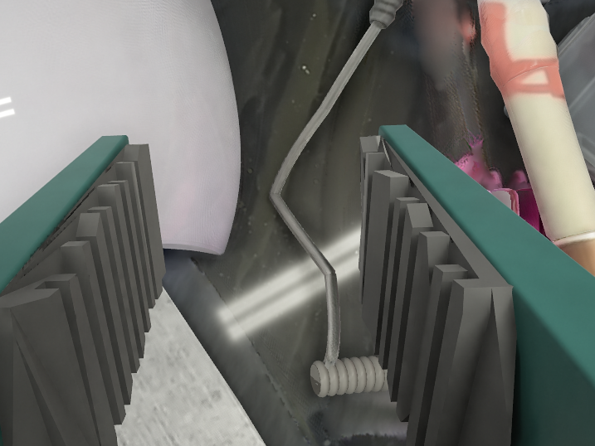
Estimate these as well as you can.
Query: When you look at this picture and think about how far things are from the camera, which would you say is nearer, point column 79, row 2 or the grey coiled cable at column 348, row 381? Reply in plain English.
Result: Looking at point column 79, row 2 and the grey coiled cable at column 348, row 381, the camera sits closer to point column 79, row 2.
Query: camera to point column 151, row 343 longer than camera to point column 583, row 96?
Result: Nope
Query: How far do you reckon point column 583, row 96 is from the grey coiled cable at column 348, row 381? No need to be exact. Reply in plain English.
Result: Measured point to point, point column 583, row 96 and the grey coiled cable at column 348, row 381 are 13cm apart.
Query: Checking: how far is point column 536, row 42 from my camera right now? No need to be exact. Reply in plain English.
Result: Point column 536, row 42 lies at roughly 16cm from the camera.
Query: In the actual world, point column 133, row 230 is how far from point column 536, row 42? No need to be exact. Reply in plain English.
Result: In the real scene, point column 133, row 230 and point column 536, row 42 are separated by 15cm, point to point.
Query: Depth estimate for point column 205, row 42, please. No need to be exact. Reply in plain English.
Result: Along the camera's viewing axis, point column 205, row 42 is 14cm out.
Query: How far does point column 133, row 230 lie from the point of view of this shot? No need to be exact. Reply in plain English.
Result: The camera is separated from point column 133, row 230 by 6cm.
